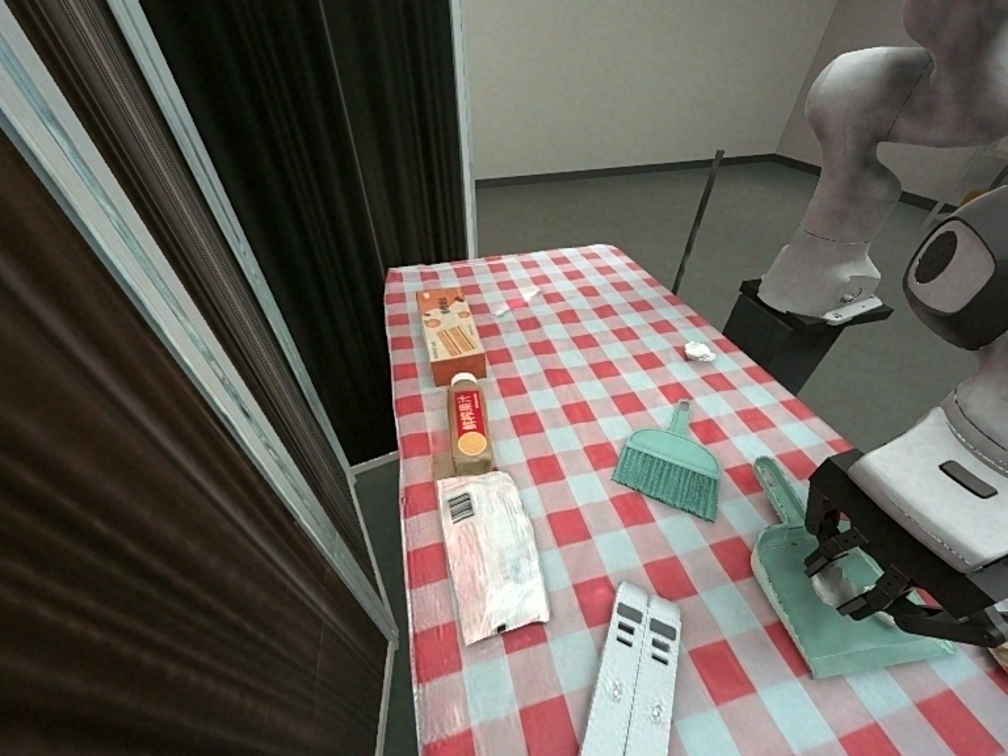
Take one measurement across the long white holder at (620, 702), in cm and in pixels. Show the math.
True size ≈ 6.2 cm
Opposite edges: (598, 668), (674, 684)
Size in pixels = √((674 - 598)² + (684 - 668)²) = 78 px
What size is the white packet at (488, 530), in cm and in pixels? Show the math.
True size ≈ 16.7 cm
Opposite edges: (478, 475), (507, 629)
Size in pixels = √((507 - 478)² + (629 - 475)²) = 157 px
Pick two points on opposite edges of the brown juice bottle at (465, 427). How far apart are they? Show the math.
True size ≈ 5.2 cm
Opposite edges: (449, 429), (489, 426)
Size in pixels = √((489 - 449)² + (429 - 426)²) = 40 px
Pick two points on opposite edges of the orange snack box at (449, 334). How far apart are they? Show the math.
True size ≈ 8.9 cm
Opposite edges: (423, 341), (476, 328)
Size in pixels = √((476 - 423)² + (341 - 328)²) = 55 px
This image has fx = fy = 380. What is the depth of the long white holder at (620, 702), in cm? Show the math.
Depth = focal length × true size / size in pixels = 380 × 6.2 / 78 = 30.2 cm
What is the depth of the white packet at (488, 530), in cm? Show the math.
Depth = focal length × true size / size in pixels = 380 × 16.7 / 157 = 40.4 cm
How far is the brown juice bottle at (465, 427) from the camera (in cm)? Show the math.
Depth = focal length × true size / size in pixels = 380 × 5.2 / 40 = 49.4 cm
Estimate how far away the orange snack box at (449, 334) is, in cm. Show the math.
Depth = focal length × true size / size in pixels = 380 × 8.9 / 55 = 61.5 cm
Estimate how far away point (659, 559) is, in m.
0.41
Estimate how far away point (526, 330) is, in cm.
72.9
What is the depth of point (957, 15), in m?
0.43
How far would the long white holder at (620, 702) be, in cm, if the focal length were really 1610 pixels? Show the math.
Depth = focal length × true size / size in pixels = 1610 × 6.2 / 78 = 128.0 cm
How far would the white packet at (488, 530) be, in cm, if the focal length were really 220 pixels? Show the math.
Depth = focal length × true size / size in pixels = 220 × 16.7 / 157 = 23.4 cm
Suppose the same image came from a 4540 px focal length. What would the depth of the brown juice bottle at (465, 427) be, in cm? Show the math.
Depth = focal length × true size / size in pixels = 4540 × 5.2 / 40 = 590.2 cm
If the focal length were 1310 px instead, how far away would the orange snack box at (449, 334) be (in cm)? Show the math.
Depth = focal length × true size / size in pixels = 1310 × 8.9 / 55 = 212.0 cm
